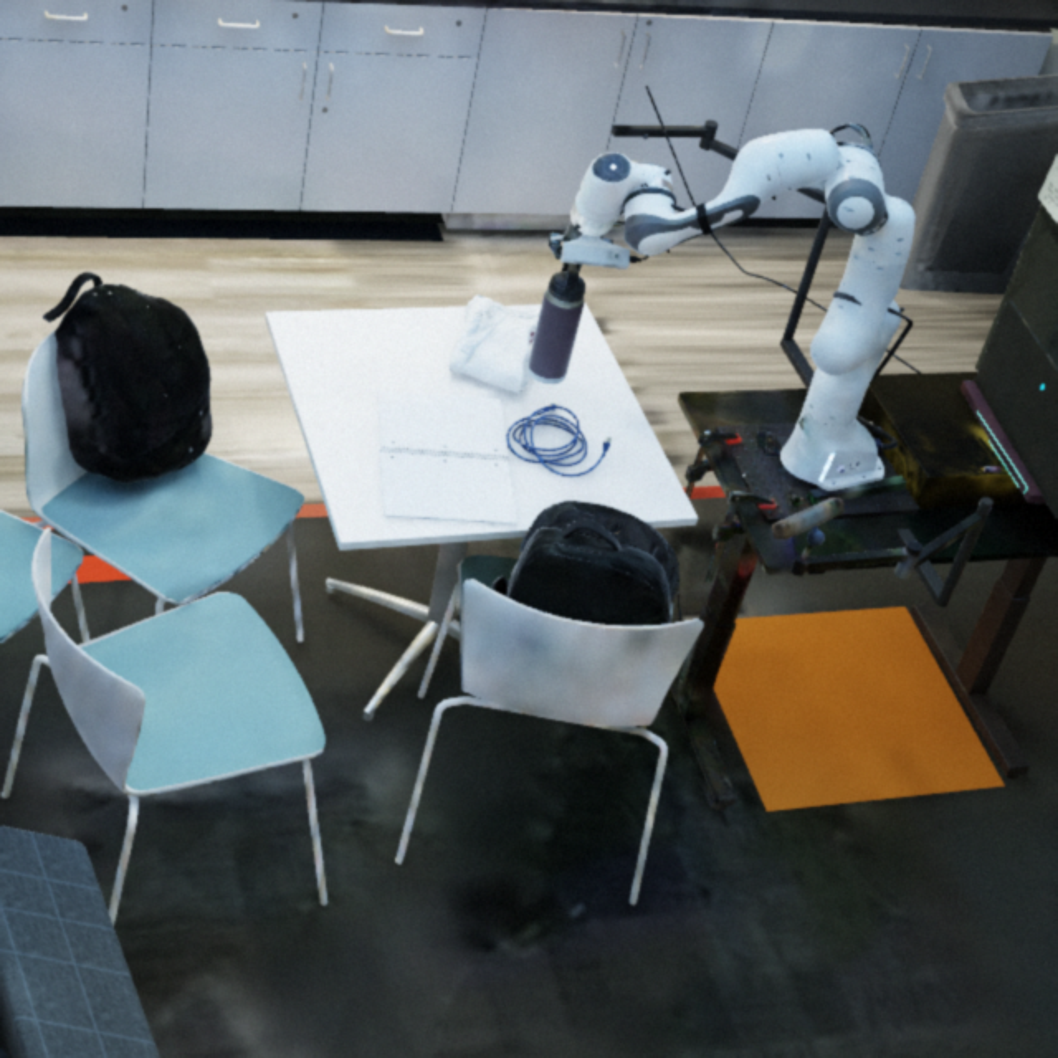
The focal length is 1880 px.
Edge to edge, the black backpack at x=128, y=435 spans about 0.32 meters.
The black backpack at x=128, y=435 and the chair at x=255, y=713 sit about 0.71 meters from each other.
